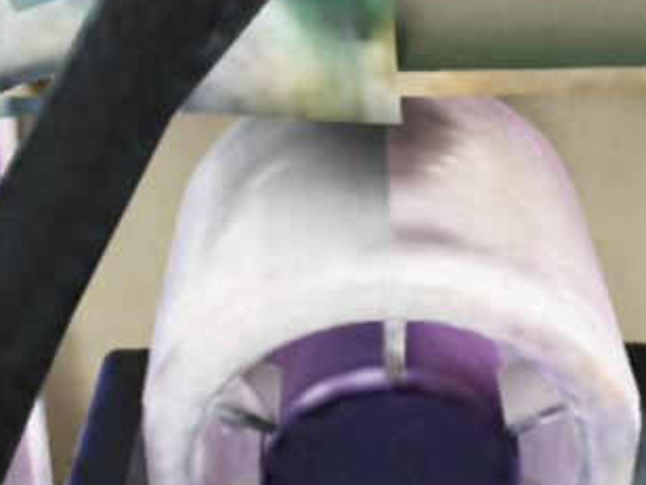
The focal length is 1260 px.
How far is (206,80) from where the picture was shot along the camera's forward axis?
14.0 centimetres

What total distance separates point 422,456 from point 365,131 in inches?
1.58

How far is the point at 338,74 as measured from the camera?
0.140m

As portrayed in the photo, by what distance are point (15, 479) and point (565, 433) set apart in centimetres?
11.4

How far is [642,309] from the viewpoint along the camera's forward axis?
24.3 cm

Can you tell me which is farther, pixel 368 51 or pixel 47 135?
pixel 368 51

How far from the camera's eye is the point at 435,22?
0.156 meters

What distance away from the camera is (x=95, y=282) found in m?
0.239

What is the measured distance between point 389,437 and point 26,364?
0.096m

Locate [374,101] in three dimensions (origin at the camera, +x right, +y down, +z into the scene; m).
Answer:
(0.006, -0.016, 0.141)

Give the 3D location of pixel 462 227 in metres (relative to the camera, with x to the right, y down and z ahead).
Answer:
(0.015, -0.002, 0.140)

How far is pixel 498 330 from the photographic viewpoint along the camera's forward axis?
0.136 m

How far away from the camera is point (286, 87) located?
0.460ft

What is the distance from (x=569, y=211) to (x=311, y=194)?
0.036 metres

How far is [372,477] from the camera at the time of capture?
0.147 meters

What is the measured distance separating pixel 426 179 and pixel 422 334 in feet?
0.059

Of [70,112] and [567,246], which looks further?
[567,246]

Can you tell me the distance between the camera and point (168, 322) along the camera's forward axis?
148 mm

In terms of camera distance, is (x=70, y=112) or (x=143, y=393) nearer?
(x=70, y=112)

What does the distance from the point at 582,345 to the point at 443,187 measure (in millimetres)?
24

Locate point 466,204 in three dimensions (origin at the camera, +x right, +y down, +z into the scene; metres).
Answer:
(0.016, -0.004, 0.144)
